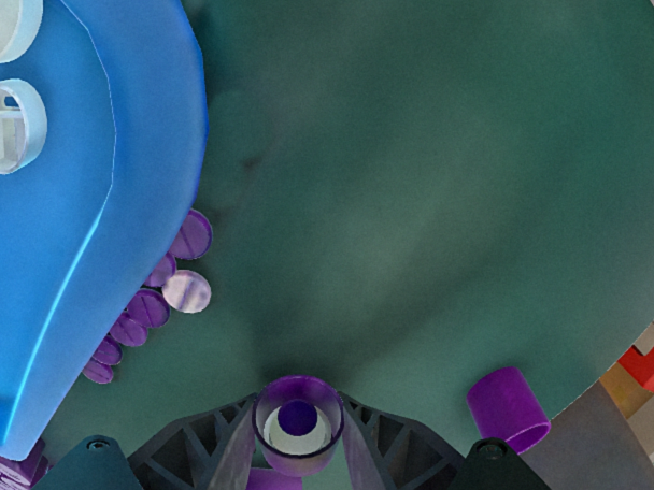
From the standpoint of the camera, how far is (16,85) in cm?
5.0

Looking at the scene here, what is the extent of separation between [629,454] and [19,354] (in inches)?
13.55

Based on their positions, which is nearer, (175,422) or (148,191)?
(148,191)

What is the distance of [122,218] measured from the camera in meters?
0.049

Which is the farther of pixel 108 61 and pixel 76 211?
pixel 76 211

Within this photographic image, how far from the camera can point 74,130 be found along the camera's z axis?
63mm

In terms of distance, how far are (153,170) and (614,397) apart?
6.260 feet

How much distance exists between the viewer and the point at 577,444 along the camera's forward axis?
0.178 m

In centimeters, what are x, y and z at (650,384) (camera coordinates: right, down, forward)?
(120.3, 50.8, 82.4)

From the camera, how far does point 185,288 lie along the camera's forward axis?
8.6cm

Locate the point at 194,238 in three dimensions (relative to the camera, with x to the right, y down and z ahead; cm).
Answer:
(-3.2, -0.2, 7.9)

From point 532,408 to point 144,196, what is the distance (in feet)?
0.459

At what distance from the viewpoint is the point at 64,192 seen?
70 millimetres

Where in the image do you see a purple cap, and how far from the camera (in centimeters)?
(287,384), 10.4 centimeters

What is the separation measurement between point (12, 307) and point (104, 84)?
0.289 feet

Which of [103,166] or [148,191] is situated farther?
[103,166]

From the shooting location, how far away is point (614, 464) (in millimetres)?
146

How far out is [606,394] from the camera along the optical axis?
18.5cm
